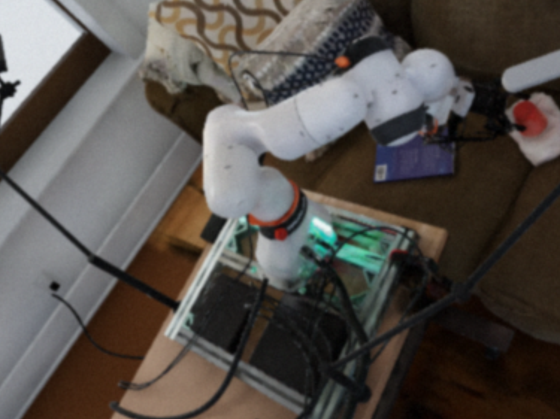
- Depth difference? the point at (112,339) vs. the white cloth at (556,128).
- ~1.09 meters
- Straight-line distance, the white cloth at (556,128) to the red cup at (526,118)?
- ~0.09 meters
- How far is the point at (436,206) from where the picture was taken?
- ~1.77 meters
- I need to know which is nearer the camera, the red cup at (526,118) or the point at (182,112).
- the red cup at (526,118)
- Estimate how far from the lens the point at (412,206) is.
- ~1.80 meters
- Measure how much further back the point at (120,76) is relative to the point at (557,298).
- ~1.07 meters
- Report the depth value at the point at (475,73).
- ~1.92 meters
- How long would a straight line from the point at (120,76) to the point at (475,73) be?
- ~1.40 meters
